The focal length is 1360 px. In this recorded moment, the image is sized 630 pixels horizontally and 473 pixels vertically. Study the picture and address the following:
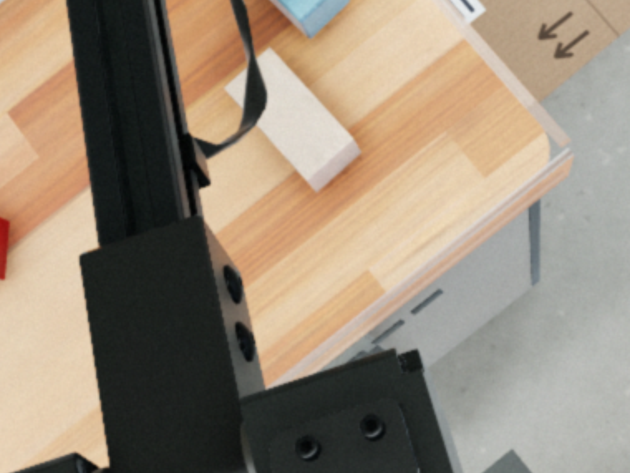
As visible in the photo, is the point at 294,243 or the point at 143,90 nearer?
the point at 143,90

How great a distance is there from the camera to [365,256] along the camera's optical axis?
65.5 centimetres

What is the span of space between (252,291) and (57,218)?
0.108m

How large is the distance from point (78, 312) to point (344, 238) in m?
0.138

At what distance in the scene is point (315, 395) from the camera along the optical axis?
0.246 meters

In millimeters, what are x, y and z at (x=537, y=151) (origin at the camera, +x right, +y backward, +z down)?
(106, -650, -40)

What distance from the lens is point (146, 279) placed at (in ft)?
0.914

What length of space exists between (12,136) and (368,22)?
0.627 feet

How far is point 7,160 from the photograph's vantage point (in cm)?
69.3

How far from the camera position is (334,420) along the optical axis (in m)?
0.241

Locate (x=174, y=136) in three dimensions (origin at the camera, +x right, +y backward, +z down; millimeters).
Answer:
(-31, -304, -22)

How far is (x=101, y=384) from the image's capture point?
27.0 centimetres

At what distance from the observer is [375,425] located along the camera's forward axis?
0.238 meters

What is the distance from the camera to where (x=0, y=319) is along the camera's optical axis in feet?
2.231

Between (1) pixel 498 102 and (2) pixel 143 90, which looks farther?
(1) pixel 498 102

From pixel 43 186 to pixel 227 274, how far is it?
1.379ft

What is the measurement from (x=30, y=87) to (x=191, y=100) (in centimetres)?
8.6

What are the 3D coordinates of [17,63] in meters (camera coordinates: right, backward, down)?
(-0.154, -0.701, -0.089)

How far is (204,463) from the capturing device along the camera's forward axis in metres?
0.256

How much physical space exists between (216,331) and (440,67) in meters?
0.416
